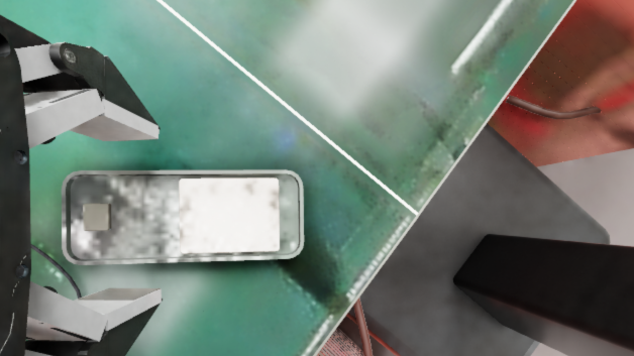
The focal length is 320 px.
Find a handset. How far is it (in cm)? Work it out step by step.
Location: (118, 219)
Edges: (61, 217), (303, 216)
Apparent span = √((303 - 61)² + (217 - 216)²) = 242 px
Actual span ≈ 12.2 cm
Distance = focal length × actual span / apparent span = 320 × 12.2 / 242 = 16.1 cm
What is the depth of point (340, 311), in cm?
18.6
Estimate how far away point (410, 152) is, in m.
0.191
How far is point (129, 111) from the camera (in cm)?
12.9
